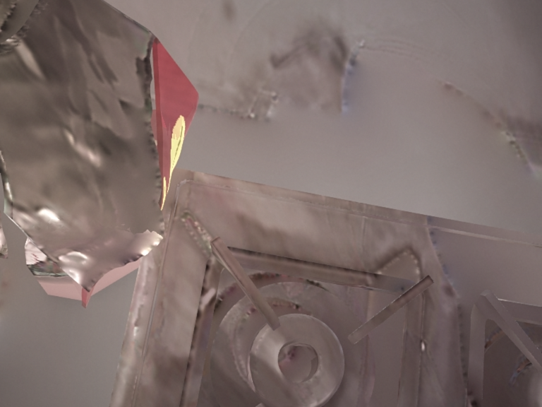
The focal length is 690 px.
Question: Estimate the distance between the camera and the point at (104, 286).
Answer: 69.4 cm.

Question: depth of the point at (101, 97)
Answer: 48.6 cm.

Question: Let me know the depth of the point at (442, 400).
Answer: 56.9 cm.

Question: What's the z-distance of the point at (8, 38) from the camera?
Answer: 51.3 cm.

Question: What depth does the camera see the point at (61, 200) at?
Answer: 46.7 cm.

